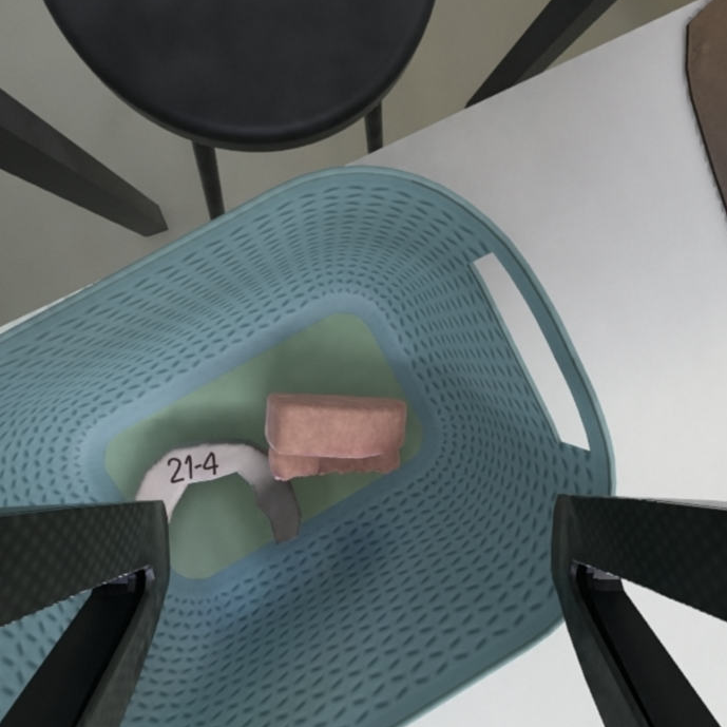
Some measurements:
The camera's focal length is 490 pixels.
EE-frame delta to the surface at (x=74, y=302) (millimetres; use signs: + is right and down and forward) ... -55, -38, +20
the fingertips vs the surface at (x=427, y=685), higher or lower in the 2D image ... higher
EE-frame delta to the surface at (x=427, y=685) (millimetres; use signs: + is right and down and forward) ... +15, +52, +33
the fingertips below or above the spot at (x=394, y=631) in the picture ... above
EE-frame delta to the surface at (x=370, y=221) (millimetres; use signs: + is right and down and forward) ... +2, -59, +58
